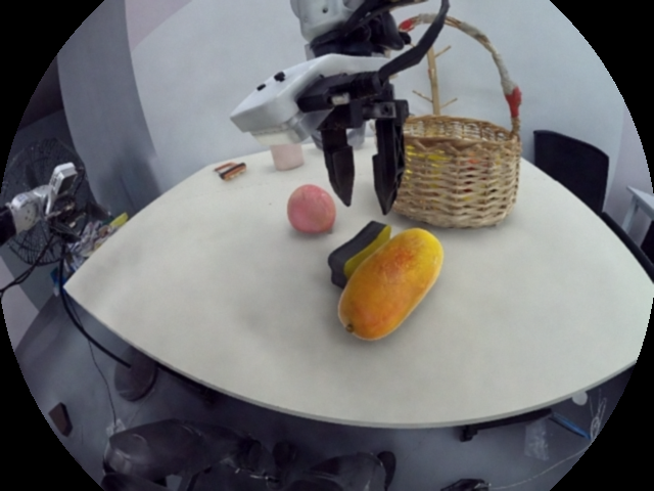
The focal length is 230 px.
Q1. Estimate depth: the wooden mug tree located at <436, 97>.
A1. 51.3 centimeters

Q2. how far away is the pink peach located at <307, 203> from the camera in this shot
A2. 24.8 centimeters

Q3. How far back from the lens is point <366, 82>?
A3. 6.7 centimeters

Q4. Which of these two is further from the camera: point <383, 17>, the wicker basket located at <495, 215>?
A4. the wicker basket located at <495, 215>

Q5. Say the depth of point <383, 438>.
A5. 59.1 centimeters

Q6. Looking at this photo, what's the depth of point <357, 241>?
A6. 19.6 centimeters

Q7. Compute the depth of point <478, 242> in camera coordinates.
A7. 21.2 centimeters

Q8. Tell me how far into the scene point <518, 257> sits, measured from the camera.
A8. 18.1 centimeters

